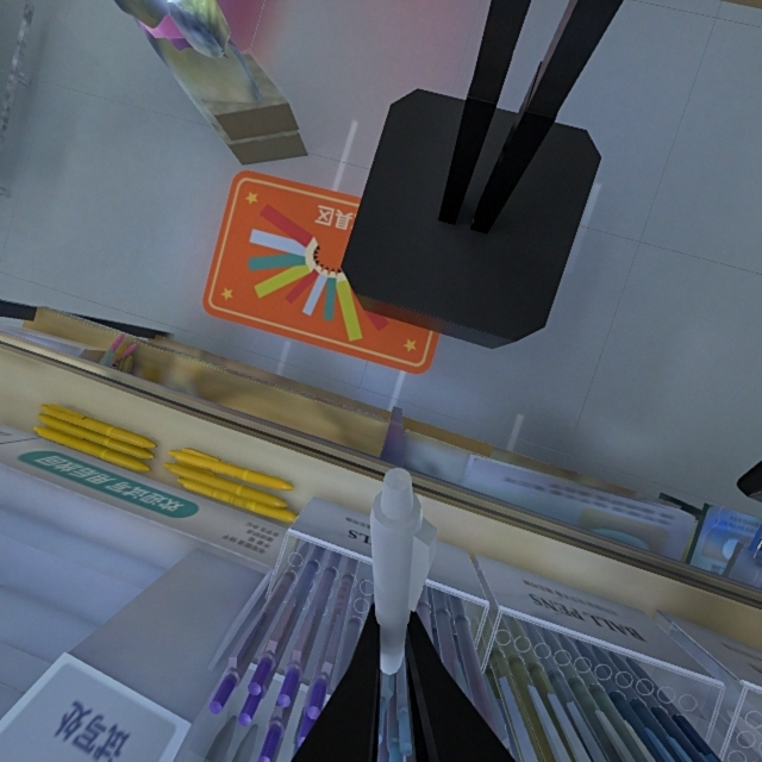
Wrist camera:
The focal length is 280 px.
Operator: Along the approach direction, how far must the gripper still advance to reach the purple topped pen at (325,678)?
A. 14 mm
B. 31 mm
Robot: B
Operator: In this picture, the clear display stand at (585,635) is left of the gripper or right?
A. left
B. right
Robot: B
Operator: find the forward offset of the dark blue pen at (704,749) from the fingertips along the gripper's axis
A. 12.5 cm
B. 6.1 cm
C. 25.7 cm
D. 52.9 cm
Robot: B
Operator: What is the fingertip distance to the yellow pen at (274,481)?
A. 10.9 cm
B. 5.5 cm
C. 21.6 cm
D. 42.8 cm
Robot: C
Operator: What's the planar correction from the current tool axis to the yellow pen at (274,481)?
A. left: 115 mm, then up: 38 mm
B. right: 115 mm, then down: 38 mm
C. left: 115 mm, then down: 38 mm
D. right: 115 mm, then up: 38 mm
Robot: C
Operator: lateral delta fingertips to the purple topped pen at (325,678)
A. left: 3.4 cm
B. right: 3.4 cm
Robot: A
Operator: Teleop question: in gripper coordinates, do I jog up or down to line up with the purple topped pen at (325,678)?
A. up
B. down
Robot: B
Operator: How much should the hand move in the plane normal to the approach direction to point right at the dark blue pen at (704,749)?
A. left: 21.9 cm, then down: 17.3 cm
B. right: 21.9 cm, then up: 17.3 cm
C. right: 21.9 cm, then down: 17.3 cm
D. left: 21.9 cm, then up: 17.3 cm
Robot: C
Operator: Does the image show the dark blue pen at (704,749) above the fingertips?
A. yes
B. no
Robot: B
